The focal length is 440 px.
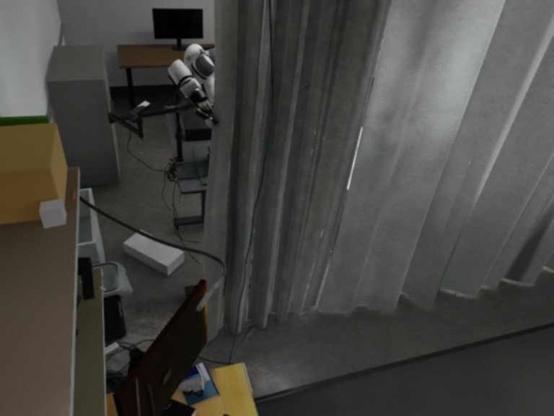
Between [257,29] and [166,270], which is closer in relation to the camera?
[257,29]

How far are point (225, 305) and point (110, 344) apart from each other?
809 mm

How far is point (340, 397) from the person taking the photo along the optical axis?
2819mm

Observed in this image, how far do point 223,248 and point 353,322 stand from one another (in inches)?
50.67

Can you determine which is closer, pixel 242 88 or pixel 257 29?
pixel 257 29

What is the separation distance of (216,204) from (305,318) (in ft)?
4.497

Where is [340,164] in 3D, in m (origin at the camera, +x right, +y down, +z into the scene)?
(0.351, -0.243, 2.462)

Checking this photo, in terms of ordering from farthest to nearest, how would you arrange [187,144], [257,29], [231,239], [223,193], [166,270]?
[166,270] → [187,144] → [231,239] → [223,193] → [257,29]

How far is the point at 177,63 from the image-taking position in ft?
6.747

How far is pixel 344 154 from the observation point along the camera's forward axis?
7.982 feet

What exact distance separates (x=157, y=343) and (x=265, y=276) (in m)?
1.436

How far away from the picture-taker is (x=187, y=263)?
364.6 centimetres

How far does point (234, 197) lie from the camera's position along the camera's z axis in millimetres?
2490

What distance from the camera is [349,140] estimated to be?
2385 millimetres

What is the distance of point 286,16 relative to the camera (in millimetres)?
1910

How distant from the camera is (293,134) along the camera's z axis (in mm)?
2350

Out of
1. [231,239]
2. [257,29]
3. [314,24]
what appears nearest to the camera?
[257,29]

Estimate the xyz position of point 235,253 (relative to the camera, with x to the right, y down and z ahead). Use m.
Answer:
(-0.248, 0.274, 2.649)

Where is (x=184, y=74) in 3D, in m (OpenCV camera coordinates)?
(-0.429, -0.619, 2.046)

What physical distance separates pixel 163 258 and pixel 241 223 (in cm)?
130.1

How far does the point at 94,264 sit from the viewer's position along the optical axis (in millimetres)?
2846

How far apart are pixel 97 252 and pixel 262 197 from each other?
45.79 inches

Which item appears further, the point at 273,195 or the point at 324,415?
the point at 324,415
